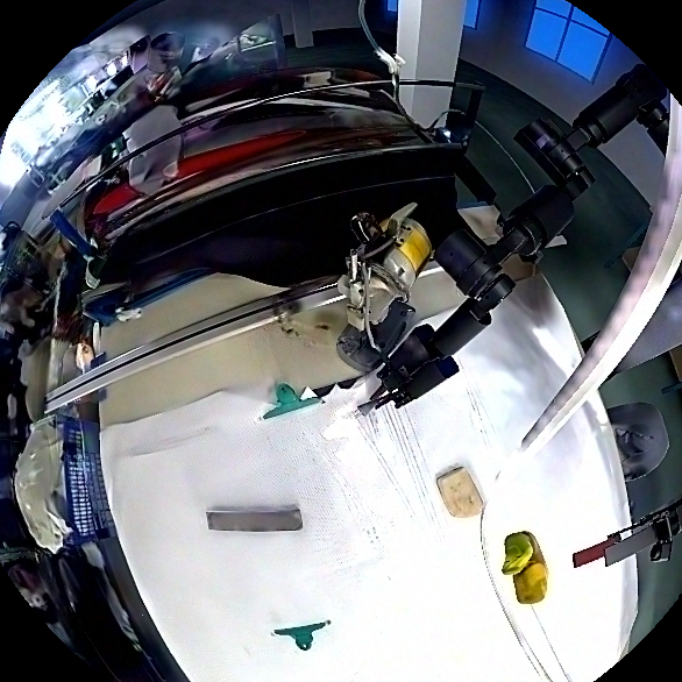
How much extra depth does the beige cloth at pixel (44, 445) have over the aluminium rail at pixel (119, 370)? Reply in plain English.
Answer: Estimated 23.2 cm.
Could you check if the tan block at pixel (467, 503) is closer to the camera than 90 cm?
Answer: yes
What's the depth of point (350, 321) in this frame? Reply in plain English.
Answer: It's about 53.6 cm away.
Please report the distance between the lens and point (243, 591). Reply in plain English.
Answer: 47.1 cm.
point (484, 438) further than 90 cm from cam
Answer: no
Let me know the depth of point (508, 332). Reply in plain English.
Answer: I'd estimate 67.2 cm.
